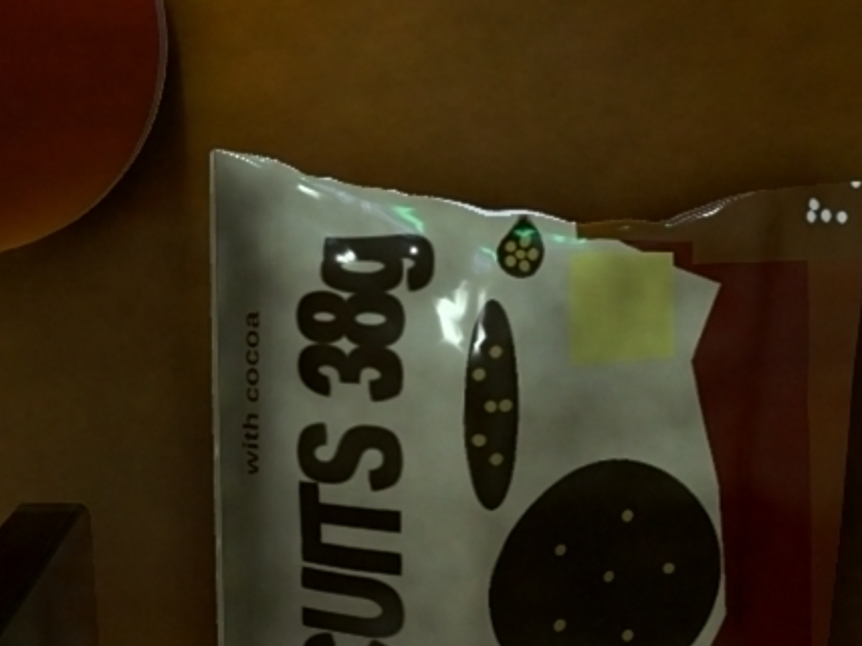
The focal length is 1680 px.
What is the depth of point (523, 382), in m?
0.175
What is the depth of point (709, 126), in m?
0.200
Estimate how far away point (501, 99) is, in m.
0.204
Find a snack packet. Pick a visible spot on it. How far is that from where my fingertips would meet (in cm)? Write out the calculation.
Where the fingertips would meet: pixel (505, 540), depth ≈ 18.9 cm
Snack packet: pixel (533, 431), depth ≈ 17.5 cm
Forward = object depth − fingertip depth = 17.5 − 18.9 = -1.4 cm
Right of the fingertips ≈ 0.3 cm
Down from the fingertips ≈ -1.4 cm
Distance = √(forward² + right² + down²) = √((-1.4)² + 0.3² + (-1.4)²) = 2.0 cm
